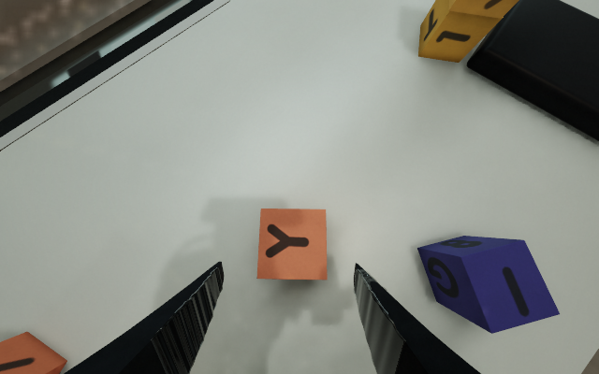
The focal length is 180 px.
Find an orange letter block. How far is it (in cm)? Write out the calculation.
Pixel: (283, 233)
Edges: (292, 208), (292, 279)
Size in the image = 279 - 208 = 71 px
Real size ≈ 4.9 cm
Depth = focal length × real size / size in the image = 180 × 4.9 / 71 = 12.4 cm
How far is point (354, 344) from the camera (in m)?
0.159
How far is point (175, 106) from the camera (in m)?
0.209
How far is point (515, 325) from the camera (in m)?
0.118
